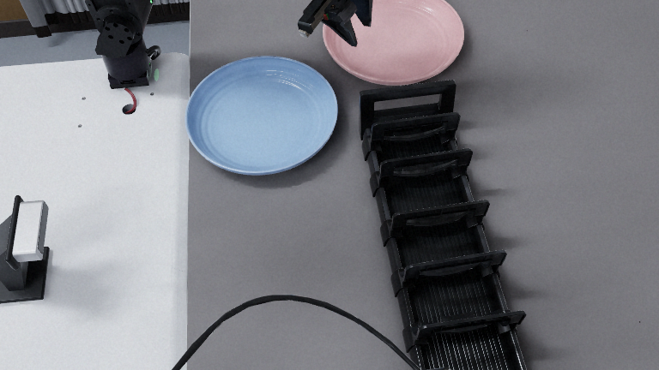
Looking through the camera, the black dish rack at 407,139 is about 82.8 cm away.
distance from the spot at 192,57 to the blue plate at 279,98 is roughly 15.5 cm
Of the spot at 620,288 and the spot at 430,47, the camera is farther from the spot at 430,47.
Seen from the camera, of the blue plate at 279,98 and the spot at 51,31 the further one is the spot at 51,31.
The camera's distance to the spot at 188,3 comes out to 202.2 cm.
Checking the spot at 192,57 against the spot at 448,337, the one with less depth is the spot at 448,337.
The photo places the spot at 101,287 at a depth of 74.7 cm.
